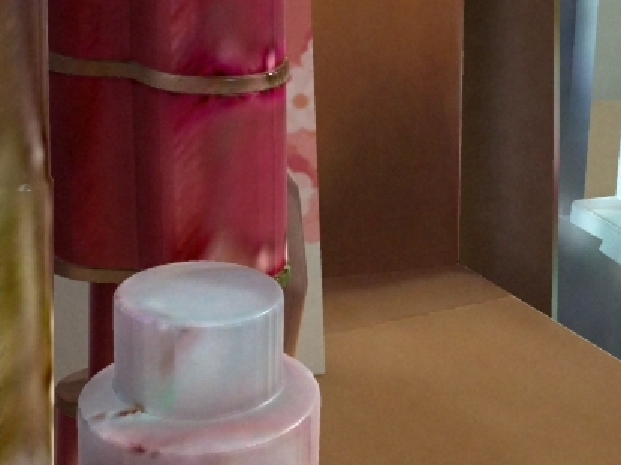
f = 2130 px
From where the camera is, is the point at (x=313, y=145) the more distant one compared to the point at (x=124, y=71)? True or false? True
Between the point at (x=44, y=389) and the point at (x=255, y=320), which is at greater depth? The point at (x=44, y=389)
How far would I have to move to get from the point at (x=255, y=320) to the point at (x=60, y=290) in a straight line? 14.1 centimetres
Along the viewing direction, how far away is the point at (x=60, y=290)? 42.0 centimetres
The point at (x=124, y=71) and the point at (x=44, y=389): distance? 5.4 centimetres
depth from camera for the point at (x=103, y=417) 29.0 centimetres
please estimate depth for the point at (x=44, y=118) 32.2 centimetres
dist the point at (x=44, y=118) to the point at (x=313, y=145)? 11.9 centimetres
